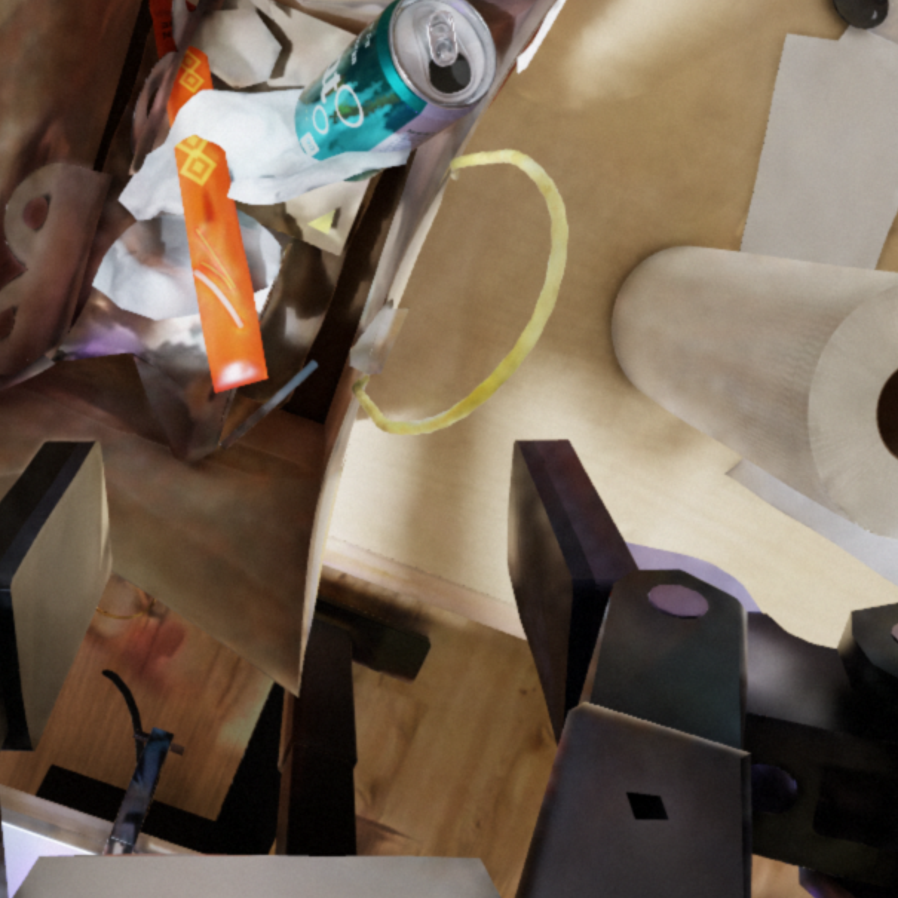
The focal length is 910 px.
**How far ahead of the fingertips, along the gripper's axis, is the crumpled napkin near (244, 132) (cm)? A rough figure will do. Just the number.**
35

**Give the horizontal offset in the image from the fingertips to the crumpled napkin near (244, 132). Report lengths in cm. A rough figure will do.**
left: 5

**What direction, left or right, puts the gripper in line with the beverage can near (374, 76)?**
right

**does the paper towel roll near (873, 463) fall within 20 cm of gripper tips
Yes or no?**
no

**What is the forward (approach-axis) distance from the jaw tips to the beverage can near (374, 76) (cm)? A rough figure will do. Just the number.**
29

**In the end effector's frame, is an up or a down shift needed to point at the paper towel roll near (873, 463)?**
down

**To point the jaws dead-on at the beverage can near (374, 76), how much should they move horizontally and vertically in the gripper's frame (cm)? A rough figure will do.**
right: 2, up: 5

